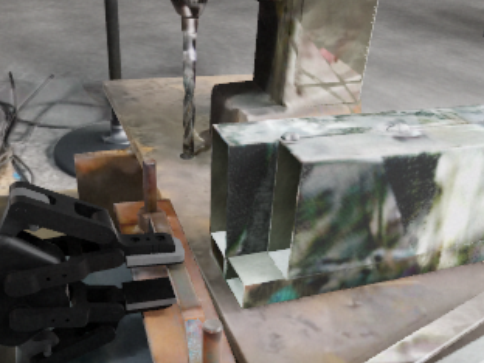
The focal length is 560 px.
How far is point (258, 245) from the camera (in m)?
0.436
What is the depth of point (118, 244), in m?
0.344
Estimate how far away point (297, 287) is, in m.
0.427
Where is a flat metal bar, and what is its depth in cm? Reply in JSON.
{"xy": [425, 349], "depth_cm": 38.9}
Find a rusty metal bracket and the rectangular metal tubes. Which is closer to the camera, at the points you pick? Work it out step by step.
Rusty metal bracket: pixel (182, 348), depth ≈ 36.1 cm
Rectangular metal tubes: pixel (382, 186), depth ≈ 40.0 cm
Comparison: 36.1 < 40.0
Closer to the camera: rusty metal bracket
